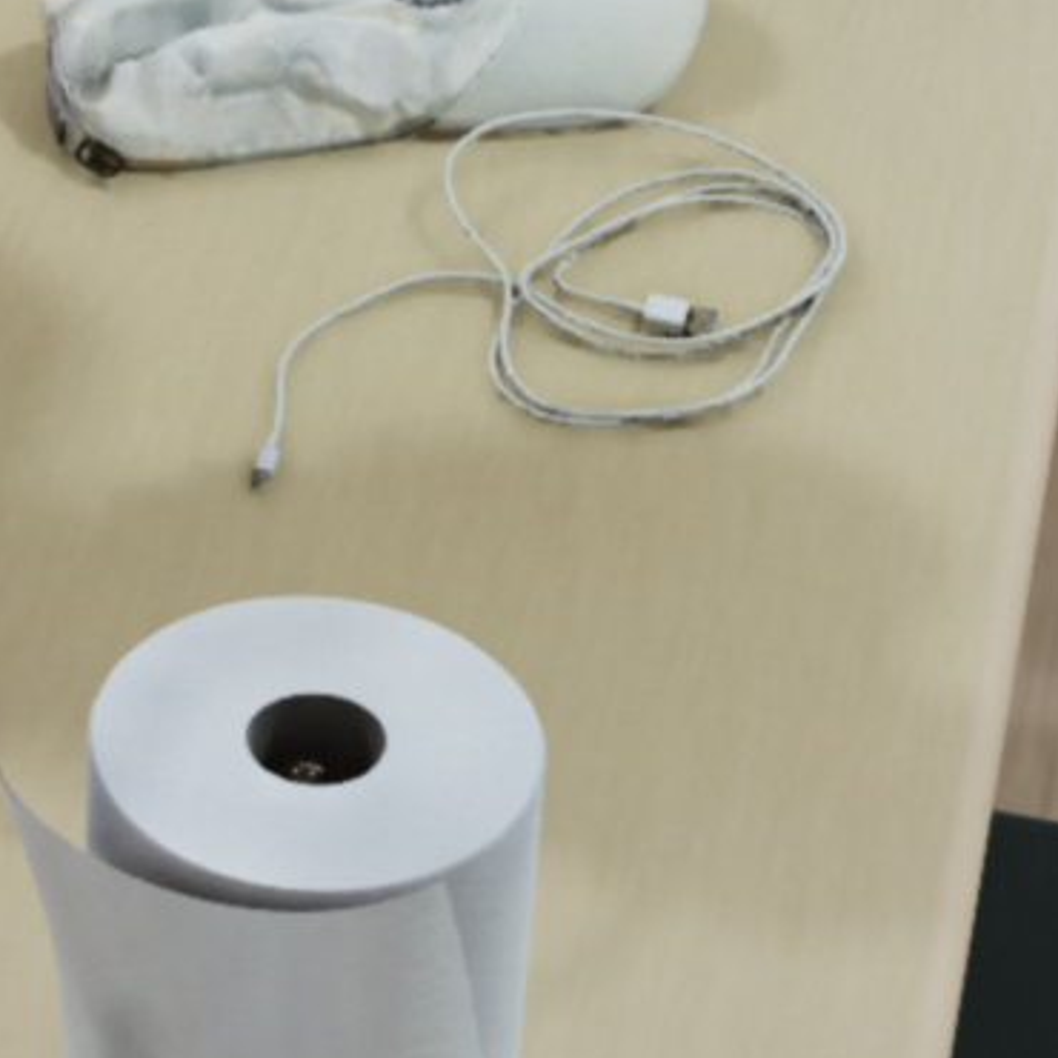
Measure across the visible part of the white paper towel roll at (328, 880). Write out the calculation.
True span ≈ 14.9 cm
Edges: (34, 880), (534, 880)
Apparent span = 534 - 34 = 500 px
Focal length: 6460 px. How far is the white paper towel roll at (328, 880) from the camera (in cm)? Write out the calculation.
Depth = focal length · true span / apparent span = 6460 · 14.9 / 500 = 192.5 cm
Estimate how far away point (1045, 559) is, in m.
3.683
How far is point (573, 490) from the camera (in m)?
2.488
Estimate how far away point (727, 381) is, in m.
2.550
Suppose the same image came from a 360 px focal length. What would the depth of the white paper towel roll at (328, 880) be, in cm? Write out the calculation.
Depth = focal length · true span / apparent span = 360 · 14.9 / 500 = 10.7 cm
